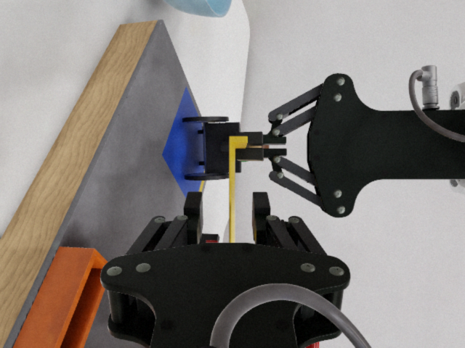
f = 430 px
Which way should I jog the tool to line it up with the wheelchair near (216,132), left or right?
left
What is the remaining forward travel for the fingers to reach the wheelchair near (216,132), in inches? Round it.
8 in
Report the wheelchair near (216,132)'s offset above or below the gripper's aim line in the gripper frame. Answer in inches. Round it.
down 1 in
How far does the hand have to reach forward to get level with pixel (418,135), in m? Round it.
0.05 m
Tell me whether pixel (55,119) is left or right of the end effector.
left
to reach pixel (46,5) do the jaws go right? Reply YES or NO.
NO
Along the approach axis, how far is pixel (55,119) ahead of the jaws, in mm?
109 mm
